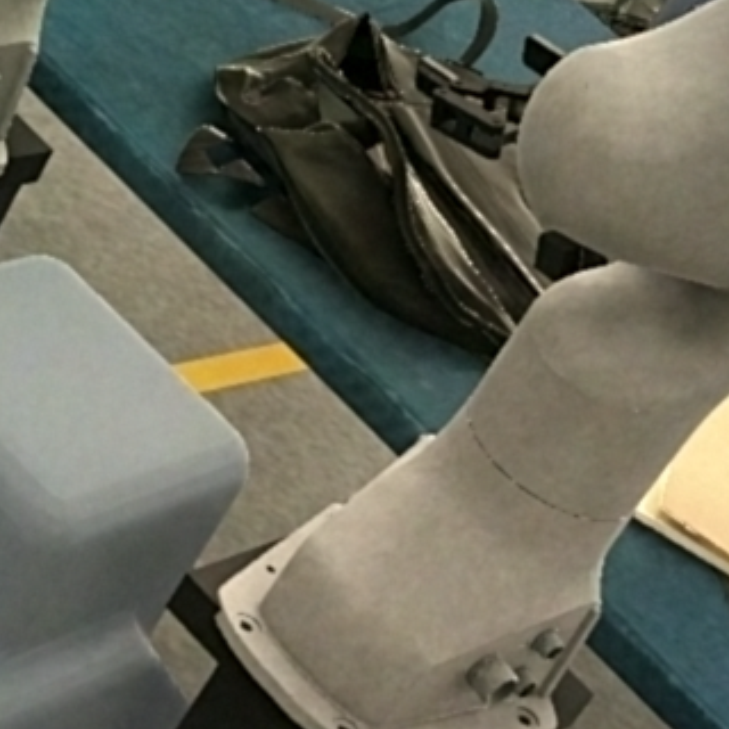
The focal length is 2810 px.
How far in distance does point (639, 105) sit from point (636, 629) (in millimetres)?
491

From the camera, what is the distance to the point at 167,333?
10.680 feet

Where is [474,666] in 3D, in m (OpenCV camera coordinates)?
(0.059, 0.162, 1.513)

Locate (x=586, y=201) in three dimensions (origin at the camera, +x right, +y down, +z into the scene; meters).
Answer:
(0.109, -0.080, 1.373)

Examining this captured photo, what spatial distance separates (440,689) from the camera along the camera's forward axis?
4.959ft

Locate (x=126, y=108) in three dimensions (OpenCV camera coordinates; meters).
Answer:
(-0.165, -0.178, 1.948)

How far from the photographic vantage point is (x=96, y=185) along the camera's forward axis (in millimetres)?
3433

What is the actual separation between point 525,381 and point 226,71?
0.588 meters

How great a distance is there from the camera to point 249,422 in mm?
3197

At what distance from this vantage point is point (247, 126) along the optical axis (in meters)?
1.926

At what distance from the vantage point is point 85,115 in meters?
1.936

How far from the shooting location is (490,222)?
201.6 cm

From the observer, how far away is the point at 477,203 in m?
2.026

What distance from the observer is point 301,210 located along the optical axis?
1.897 m

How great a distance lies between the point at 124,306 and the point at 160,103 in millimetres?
1289
